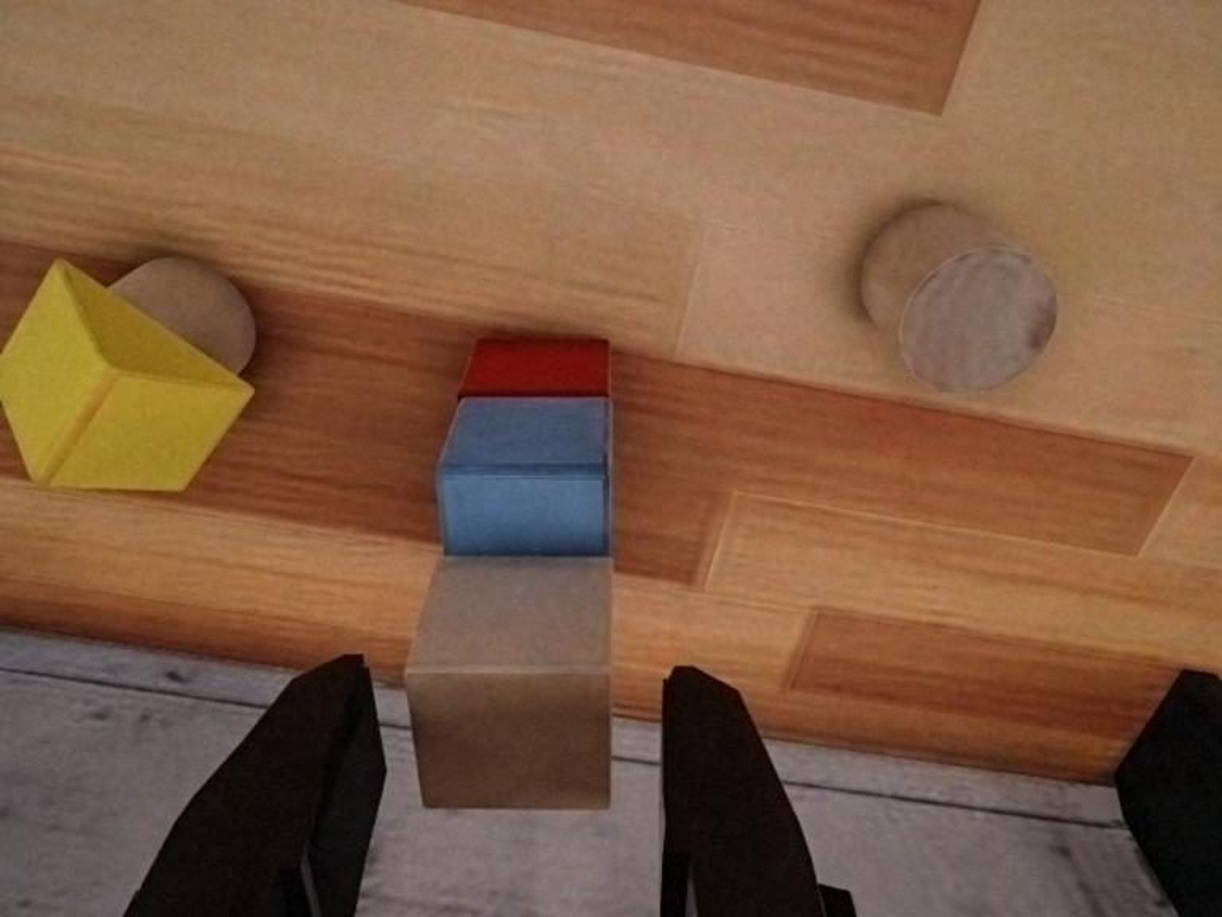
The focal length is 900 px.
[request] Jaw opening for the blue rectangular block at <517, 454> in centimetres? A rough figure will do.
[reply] 3
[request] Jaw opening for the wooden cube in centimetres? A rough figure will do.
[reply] 3
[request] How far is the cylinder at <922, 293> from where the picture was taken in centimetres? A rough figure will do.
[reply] 16
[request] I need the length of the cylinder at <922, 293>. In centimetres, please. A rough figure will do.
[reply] 4
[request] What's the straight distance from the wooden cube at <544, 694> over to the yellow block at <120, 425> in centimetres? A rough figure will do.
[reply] 9
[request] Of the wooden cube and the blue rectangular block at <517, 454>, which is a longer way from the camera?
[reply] blue rectangular block
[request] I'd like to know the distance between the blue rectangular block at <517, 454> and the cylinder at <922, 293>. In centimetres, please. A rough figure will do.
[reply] 8
